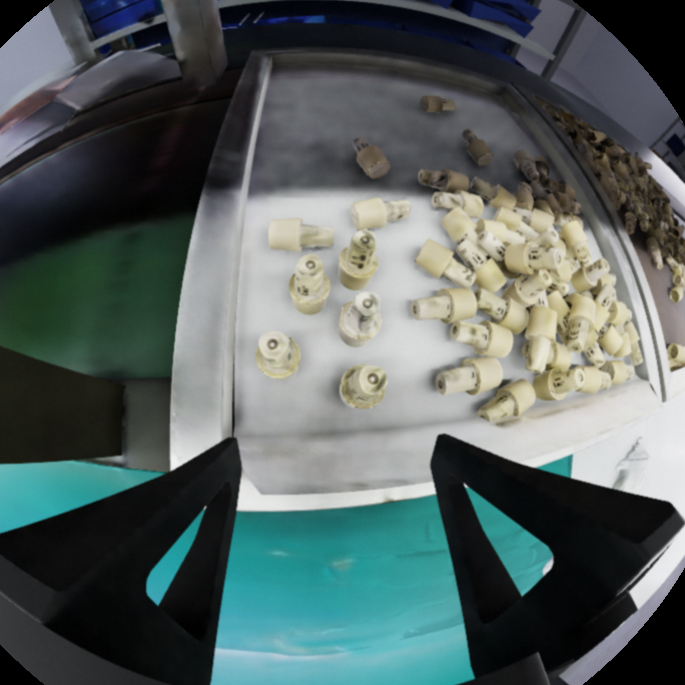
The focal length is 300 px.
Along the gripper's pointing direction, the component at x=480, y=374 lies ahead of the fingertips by 5.6 centimetres.
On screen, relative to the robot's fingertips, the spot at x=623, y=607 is lower.
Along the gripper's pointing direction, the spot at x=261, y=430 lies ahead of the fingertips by 5.3 centimetres.
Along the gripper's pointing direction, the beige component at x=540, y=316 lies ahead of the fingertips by 6.7 centimetres.
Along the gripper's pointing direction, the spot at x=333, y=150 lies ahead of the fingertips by 18.5 centimetres.
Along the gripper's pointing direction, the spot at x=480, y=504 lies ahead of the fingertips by 3.2 centimetres.
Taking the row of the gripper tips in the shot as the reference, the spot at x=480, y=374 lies above it.
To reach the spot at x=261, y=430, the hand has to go left.
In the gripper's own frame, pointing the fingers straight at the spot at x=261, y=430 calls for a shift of 3.6 centimetres to the left and 2.9 centimetres down.
